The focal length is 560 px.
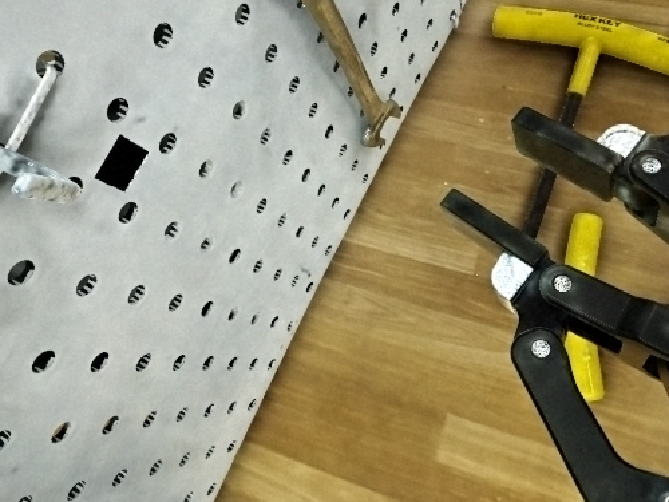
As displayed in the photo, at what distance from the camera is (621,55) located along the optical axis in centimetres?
32.7

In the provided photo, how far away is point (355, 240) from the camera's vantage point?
363 mm

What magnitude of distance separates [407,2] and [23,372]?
0.245 meters

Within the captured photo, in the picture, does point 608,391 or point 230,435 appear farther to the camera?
point 230,435

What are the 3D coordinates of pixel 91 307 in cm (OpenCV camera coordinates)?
(-7.7, 1.7, 18.8)

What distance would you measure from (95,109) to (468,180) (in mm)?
248

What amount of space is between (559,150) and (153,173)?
131mm

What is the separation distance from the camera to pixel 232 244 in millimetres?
247

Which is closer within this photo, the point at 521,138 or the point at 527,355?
the point at 527,355

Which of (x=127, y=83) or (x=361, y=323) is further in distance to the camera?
(x=361, y=323)

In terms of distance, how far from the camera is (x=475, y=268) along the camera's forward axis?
0.340 m

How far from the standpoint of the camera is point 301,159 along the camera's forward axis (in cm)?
26.9

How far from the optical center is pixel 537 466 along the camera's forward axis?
0.312 meters

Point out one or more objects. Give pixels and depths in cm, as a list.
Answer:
- smaller wrench [339, 35]: 22.4 cm

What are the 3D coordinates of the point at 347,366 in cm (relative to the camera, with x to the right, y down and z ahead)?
(0.9, 6.9, 35.0)

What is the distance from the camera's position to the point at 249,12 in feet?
0.618

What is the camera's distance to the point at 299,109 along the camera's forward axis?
0.245 metres

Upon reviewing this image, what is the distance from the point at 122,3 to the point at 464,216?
0.114 metres
